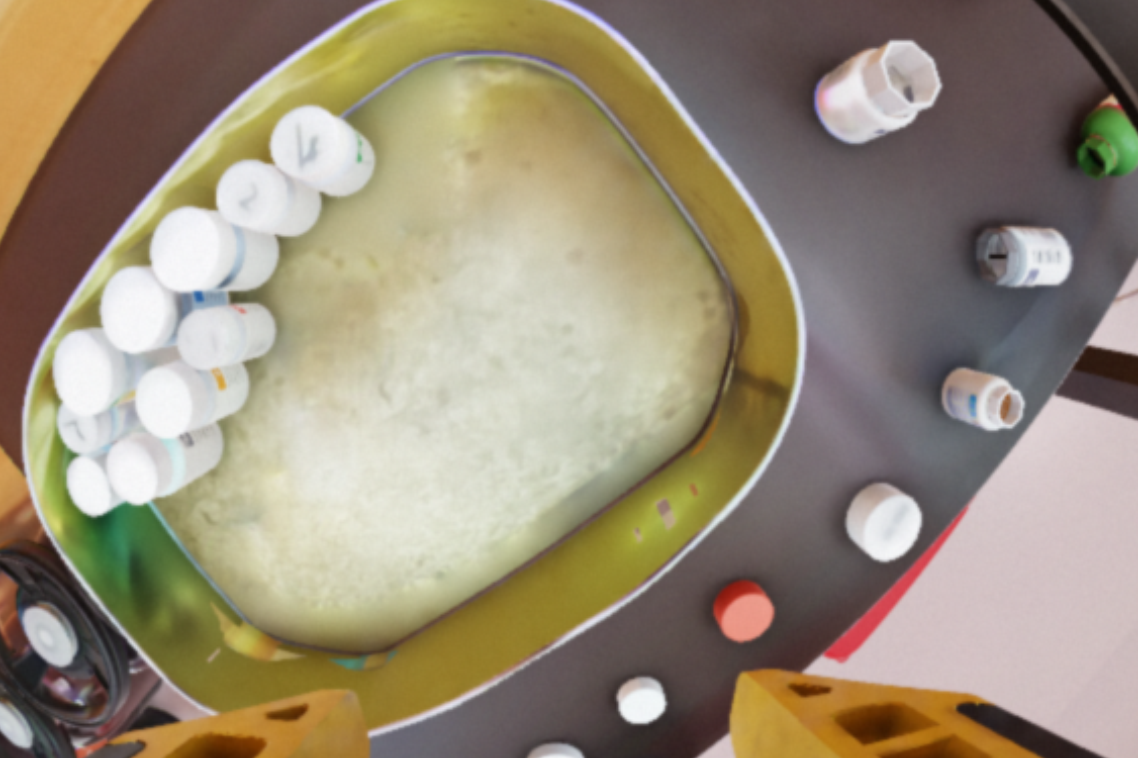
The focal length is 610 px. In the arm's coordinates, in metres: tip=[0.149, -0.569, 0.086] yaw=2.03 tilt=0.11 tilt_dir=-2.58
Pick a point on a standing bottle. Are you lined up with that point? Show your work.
Standing bottle: at (318, 148)
Going straight down, the gripper lands at: (541, 439)
Error right in the image ≈ -0.074 m
Error up in the image ≈ 0.121 m
Image right, in the arm's axes = (cos(yaw), sin(yaw)) = (cos(2.03), sin(2.03)) = (-0.443, 0.896)
Image up, in the arm's axes = (-sin(yaw), cos(yaw)) = (-0.896, -0.443)
Move = error right × image right + error up × image up = -0.074 × (-0.443, 0.896) + 0.121 × (-0.896, -0.443) = (-0.076, -0.120) m
Goal = tip + move = (0.149, -0.569) + (-0.076, -0.120) = (0.073, -0.689) m
Distance to move = √((-0.076)² + (-0.120)²) = 0.142 m
Lined up (within 0.02 m)? 0.142 ≥ 0.02, so no
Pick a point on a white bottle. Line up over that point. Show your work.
White bottle: at (896, 96)
Going straight down, the gripper lands at: (541, 439)
Error right in the image ≈ 0.141 m
Error up in the image ≈ 0.140 m
Image right, in the arm's axes = (cos(yaw), sin(yaw)) = (cos(2.03), sin(2.03)) = (-0.443, 0.896)
Image up, in the arm's axes = (-sin(yaw), cos(yaw)) = (-0.896, -0.443)
Move = error right × image right + error up × image up = 0.141 × (-0.443, 0.896) + 0.140 × (-0.896, -0.443) = (-0.188, 0.064) m
Goal = tip + move = (0.149, -0.569) + (-0.188, 0.064) = (-0.039, -0.505) m
Distance to move = √((-0.188)² + 0.064²) = 0.199 m
Already lined up (within 0.02 m)? 0.199 ≥ 0.02, so no
